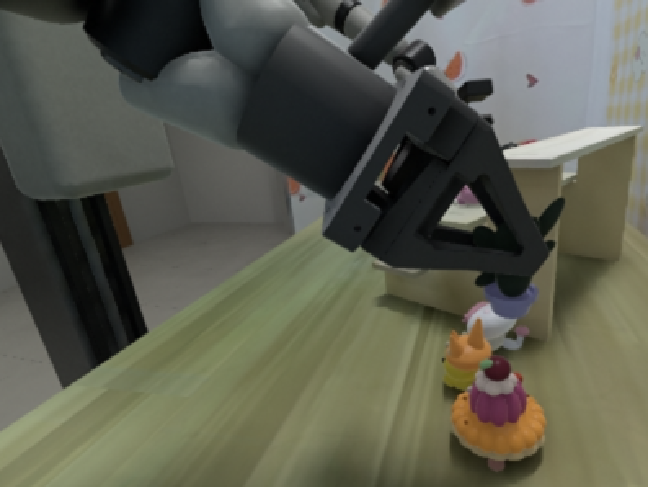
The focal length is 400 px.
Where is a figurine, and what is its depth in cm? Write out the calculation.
Location: (500, 422)
Edge pixels: (460, 441), (526, 393)
Size in pixels = √((526 - 460)² + (441 - 393)²) = 82 px
Real size ≈ 4.9 cm
Distance = focal length · real size / size in pixels = 400 · 4.9 / 82 = 23.9 cm
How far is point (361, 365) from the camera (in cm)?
35.0
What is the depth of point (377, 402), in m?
0.302
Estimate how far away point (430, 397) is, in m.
0.302
